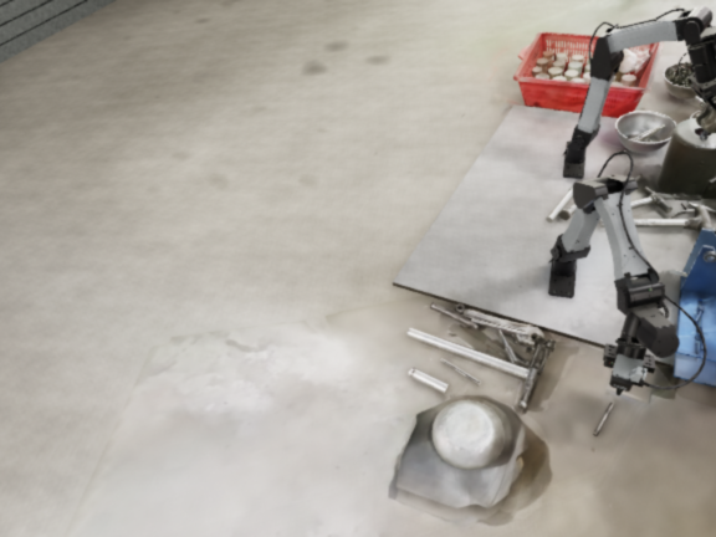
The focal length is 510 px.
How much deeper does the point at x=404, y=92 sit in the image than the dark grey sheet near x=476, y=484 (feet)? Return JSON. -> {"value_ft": 3.9}
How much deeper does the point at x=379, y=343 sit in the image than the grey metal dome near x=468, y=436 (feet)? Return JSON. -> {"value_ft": 0.9}
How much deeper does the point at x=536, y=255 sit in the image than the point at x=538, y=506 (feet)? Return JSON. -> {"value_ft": 1.5}
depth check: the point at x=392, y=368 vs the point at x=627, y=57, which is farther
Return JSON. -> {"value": "point at x=627, y=57"}
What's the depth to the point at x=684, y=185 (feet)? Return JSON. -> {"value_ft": 5.1}
